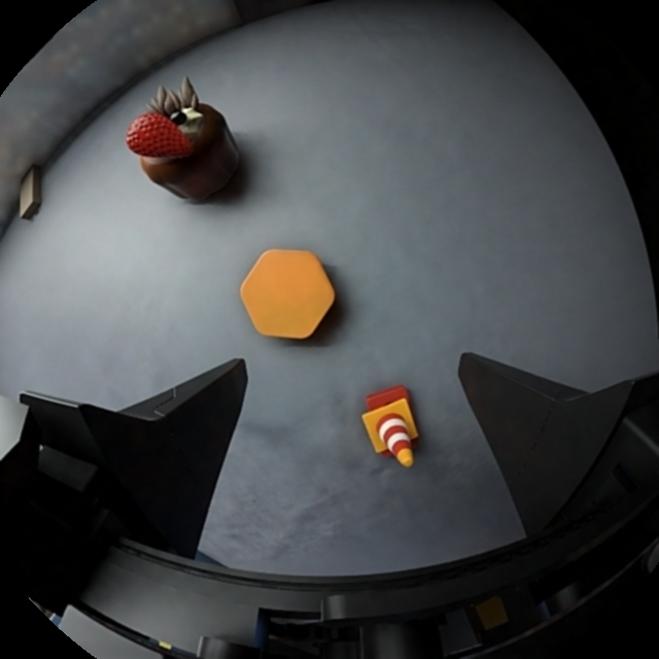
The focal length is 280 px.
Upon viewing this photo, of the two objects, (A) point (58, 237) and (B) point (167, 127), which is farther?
(A) point (58, 237)

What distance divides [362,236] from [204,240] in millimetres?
99

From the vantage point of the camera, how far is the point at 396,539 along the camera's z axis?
179 mm

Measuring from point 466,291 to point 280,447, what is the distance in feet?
0.516

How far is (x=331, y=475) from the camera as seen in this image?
172 mm

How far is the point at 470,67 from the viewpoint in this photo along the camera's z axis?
143 mm

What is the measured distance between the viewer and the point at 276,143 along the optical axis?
152 mm

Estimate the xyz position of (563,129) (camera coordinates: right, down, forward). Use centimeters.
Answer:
(22.4, -19.1, 14.7)

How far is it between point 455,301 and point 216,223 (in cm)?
15.8

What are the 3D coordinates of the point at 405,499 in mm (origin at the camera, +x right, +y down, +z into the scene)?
(56, 126, 174)

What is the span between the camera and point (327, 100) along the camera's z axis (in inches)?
5.86

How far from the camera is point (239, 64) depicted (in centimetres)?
14.4

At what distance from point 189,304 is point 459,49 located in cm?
31.9

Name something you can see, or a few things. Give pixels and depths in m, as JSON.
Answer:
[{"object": "brown chocolate cake", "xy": [179, 153], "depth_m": 0.102}, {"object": "red block", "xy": [390, 393], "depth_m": 0.160}, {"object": "toy traffic cone", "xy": [385, 419], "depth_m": 0.154}, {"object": "orange block", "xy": [274, 307], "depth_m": 0.146}]

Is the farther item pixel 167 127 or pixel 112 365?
pixel 112 365

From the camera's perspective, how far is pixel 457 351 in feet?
0.540

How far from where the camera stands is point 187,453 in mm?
61
